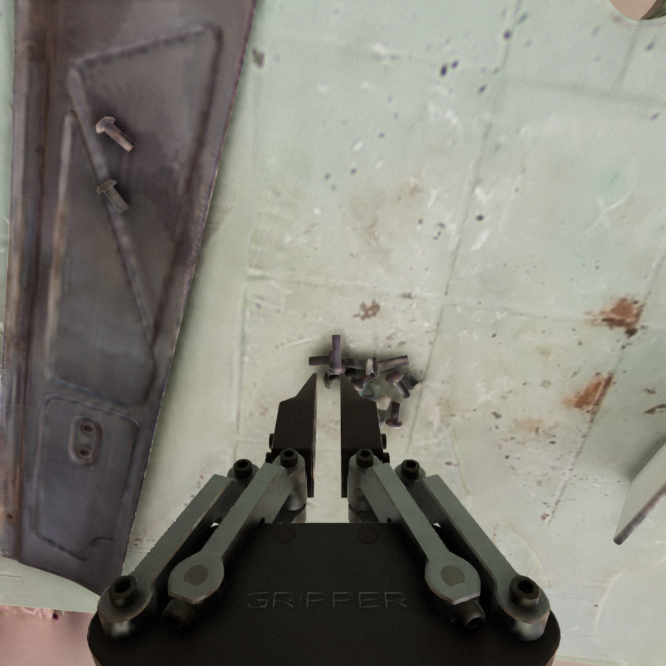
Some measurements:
At what distance from the camera does the bent metal panel seen at column 644, row 497 appear?
=> approximately 19.7 centimetres
how far between the spot at pixel column 617, row 389 and the bent metal panel seen at column 644, row 497
=> approximately 6.4 centimetres
depth from camera for the small bolt seen at column 108, row 128
=> approximately 18.5 centimetres
please estimate depth for the spot at pixel column 482, row 358
=> approximately 23.7 centimetres
Distance between the small bolt seen at column 108, row 128 and the spot at pixel column 482, row 358 please
=> approximately 19.7 centimetres
Need to know the nearer one: the spot at pixel column 652, row 298 or the spot at pixel column 252, row 36.
=> the spot at pixel column 252, row 36
What's the length of the vector from the spot at pixel column 252, row 36 to the spot at pixel column 203, row 164?
=> approximately 5.2 centimetres
What is the depth value of the spot at pixel column 203, row 164?
=> approximately 19.5 centimetres
